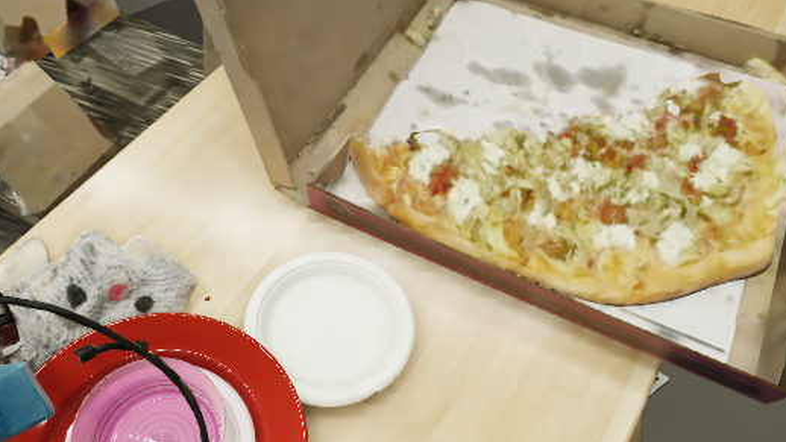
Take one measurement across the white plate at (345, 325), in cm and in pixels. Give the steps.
Physical size ≈ 15.2 cm
Opposite edges: (285, 262), (385, 387)
Size in the image = √((385 − 285)² + (387 − 262)²) = 160 px
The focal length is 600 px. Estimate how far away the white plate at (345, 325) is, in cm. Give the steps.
Depth = focal length × physical size ÷ size in the image = 600 × 15.2 ÷ 160 = 57.0 cm
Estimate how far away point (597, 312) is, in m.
0.514
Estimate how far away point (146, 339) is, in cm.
54.1
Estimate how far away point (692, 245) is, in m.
0.580
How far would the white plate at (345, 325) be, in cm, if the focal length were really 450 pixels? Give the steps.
Depth = focal length × physical size ÷ size in the image = 450 × 15.2 ÷ 160 = 42.8 cm
